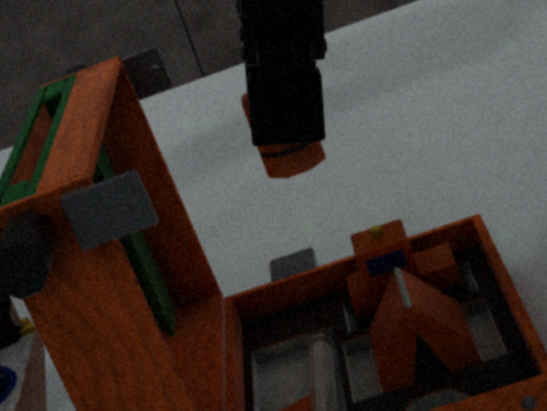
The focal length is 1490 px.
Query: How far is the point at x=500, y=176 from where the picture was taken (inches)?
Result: 22.2 inches.
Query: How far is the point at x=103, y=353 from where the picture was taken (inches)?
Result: 14.4 inches.
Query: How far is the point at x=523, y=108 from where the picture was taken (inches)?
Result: 24.6 inches.
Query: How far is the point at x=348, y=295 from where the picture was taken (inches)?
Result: 19.0 inches.
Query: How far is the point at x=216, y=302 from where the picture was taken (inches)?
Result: 18.9 inches.
